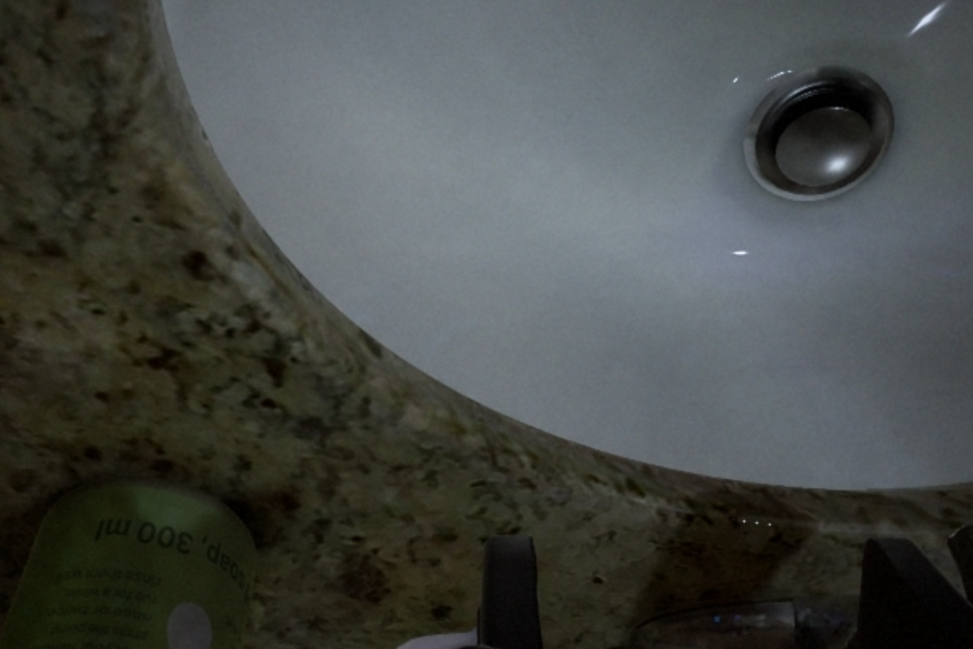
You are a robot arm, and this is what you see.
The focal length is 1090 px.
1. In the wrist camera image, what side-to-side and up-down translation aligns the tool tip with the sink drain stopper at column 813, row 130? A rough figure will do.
It needs 0.09m to the right and 0.06m up.
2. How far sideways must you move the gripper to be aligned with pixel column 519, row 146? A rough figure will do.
Something like 0.02m to the left.
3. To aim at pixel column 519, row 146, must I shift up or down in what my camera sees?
Up, in its own frame.
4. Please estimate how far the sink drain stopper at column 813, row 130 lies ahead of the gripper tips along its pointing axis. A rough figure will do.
That'd be 0.27m.
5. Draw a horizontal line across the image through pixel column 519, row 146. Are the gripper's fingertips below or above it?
In the image, the gripper's fingertips are below pixel column 519, row 146.
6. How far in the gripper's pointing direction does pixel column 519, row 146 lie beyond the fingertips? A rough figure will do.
It's 0.26m.
